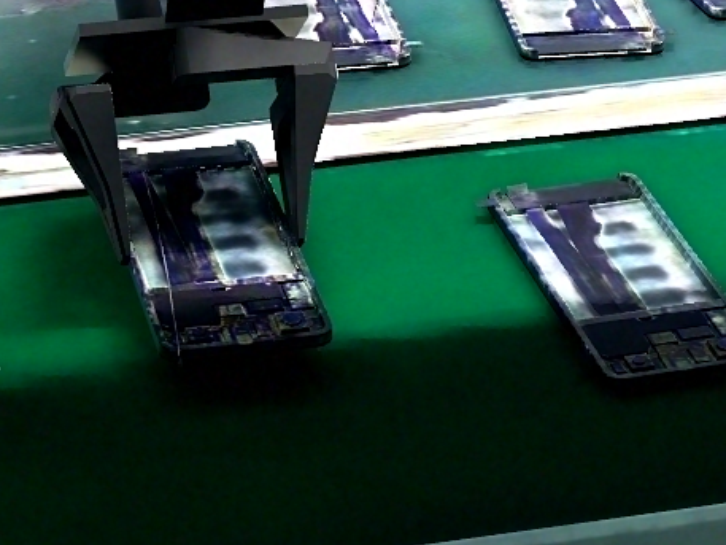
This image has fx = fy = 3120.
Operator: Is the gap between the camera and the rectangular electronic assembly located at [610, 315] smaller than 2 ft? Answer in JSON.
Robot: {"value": false}
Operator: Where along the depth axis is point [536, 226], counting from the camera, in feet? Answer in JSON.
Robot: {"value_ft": 4.7}
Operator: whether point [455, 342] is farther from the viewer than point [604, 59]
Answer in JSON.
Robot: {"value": false}
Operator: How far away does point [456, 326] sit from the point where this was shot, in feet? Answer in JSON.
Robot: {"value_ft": 4.5}
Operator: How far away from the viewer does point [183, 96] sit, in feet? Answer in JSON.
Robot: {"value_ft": 4.6}
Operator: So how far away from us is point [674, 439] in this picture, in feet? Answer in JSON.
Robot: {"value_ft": 4.3}
